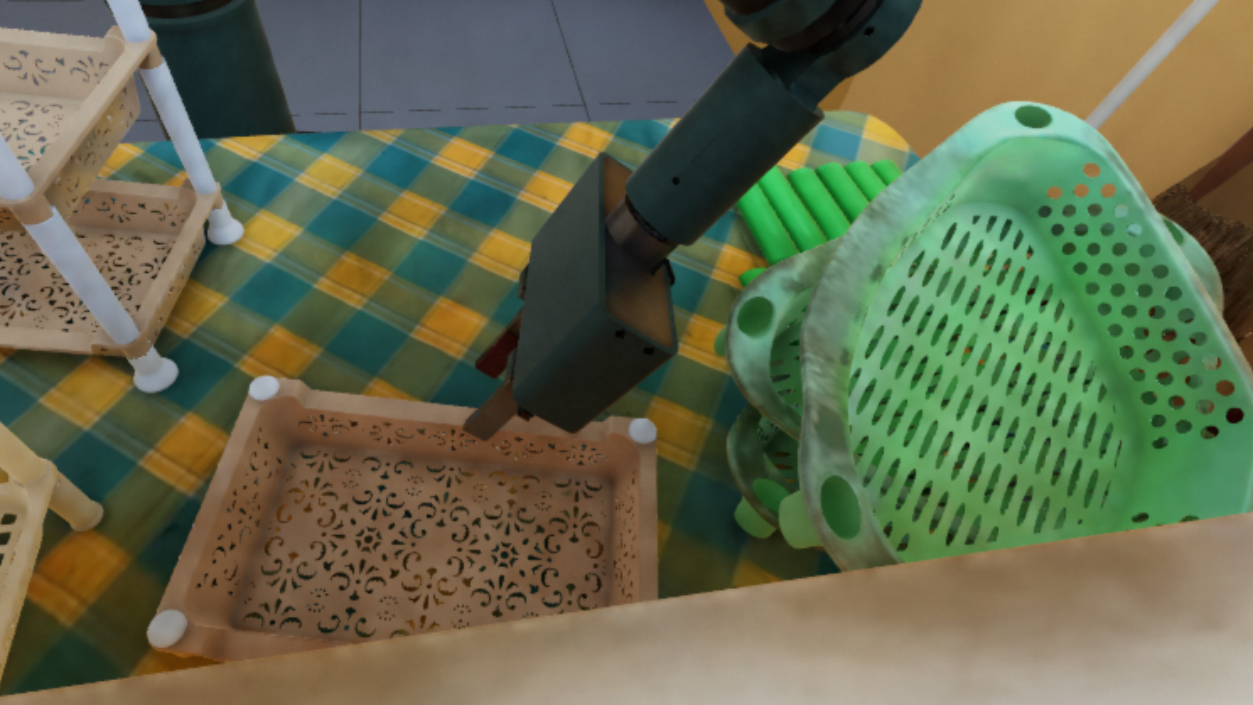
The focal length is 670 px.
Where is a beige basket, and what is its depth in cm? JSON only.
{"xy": [218, 616], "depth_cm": 39.7}
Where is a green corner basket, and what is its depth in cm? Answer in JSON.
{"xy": [835, 329], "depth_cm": 37.6}
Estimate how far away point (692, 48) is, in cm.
205.6
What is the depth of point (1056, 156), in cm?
44.4
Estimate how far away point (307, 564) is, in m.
0.43
